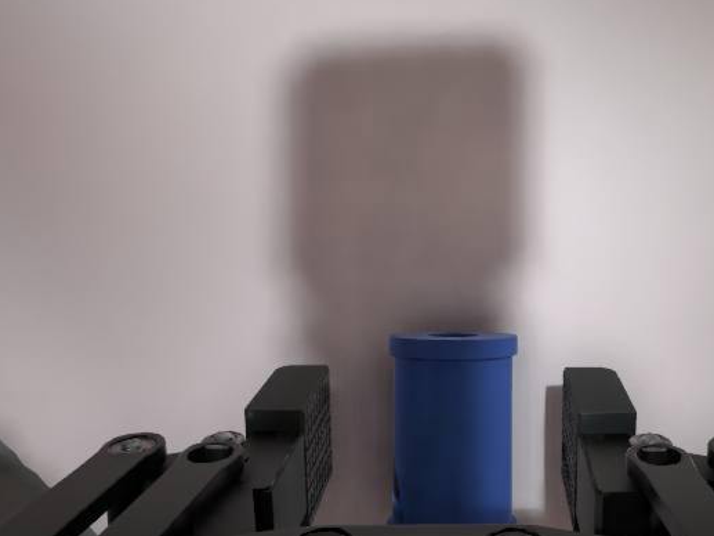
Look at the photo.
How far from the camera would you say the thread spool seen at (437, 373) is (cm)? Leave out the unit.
12.5
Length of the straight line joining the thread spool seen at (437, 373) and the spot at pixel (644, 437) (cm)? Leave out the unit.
4.0
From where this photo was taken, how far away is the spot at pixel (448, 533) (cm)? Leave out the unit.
6.8
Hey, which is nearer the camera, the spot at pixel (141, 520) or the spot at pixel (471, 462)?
spot at pixel (141, 520)
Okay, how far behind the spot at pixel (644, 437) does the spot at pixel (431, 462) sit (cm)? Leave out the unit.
3.4
